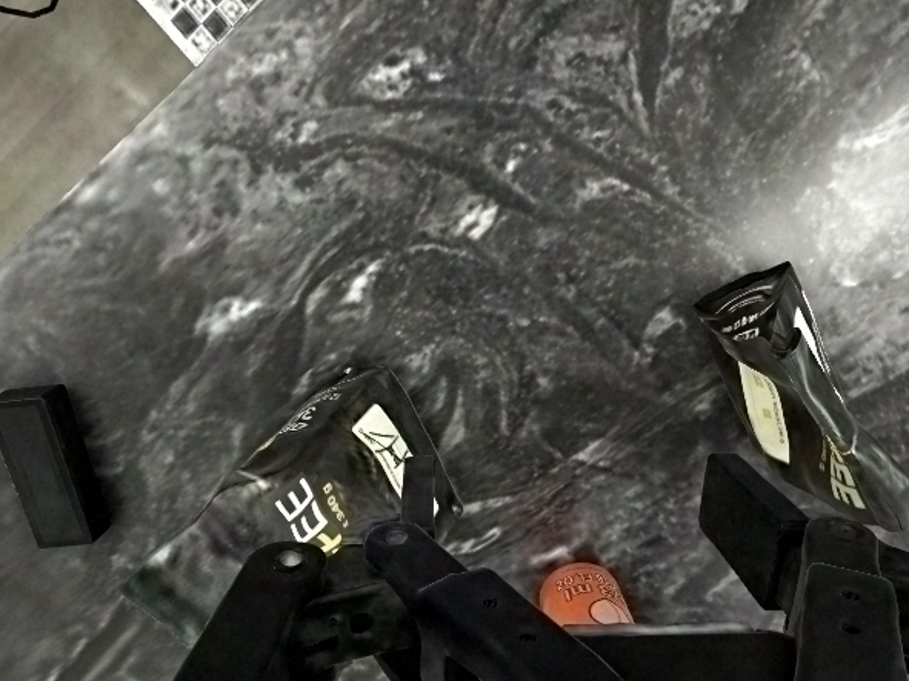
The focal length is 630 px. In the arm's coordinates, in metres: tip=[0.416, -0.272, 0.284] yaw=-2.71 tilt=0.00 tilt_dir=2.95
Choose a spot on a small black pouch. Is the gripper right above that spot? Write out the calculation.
Small black pouch: at (762, 323)
Where the gripper would land: (484, 292)
Offset right in the image: about 0.169 m
Offset up in the image: about -0.012 m
Image right, in the arm's axes = (cos(yaw), sin(yaw)) = (cos(-2.71), sin(-2.71)) = (-0.908, -0.418)
Image up, in the arm's axes = (-sin(yaw), cos(yaw)) = (0.418, -0.908)
Move = offset right * image right + offset up * image up = 0.169 * (-0.908, -0.418) + (-0.012) * (0.418, -0.908) = (-0.158, -0.060) m
Goal = tip + move = (0.416, -0.272) + (-0.158, -0.060) = (0.258, -0.332) m
Length of the move = sqrt((-0.158)^2 + (-0.060)^2) = 0.169 m
Lined up (within 0.02 m)? 0.169 >= 0.02, so no
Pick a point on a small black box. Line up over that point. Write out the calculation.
Small black box: at (39, 423)
Where the gripper would land: (484, 292)
Offset right in the image: about -0.316 m
Offset up in the image: about -0.084 m
Image right, in the arm's axes = (cos(yaw), sin(yaw)) = (cos(-2.71), sin(-2.71)) = (-0.908, -0.418)
Image up, in the arm's axes = (-sin(yaw), cos(yaw)) = (0.418, -0.908)
Move = offset right * image right + offset up * image up = -0.316 * (-0.908, -0.418) + (-0.084) * (0.418, -0.908) = (0.252, 0.208) m
Goal = tip + move = (0.416, -0.272) + (0.252, 0.208) = (0.668, -0.064) m
Length of the move = sqrt(0.252^2 + 0.208^2) = 0.327 m
Lined up to begin with (within 0.02 m)? 0.327 >= 0.02, so no
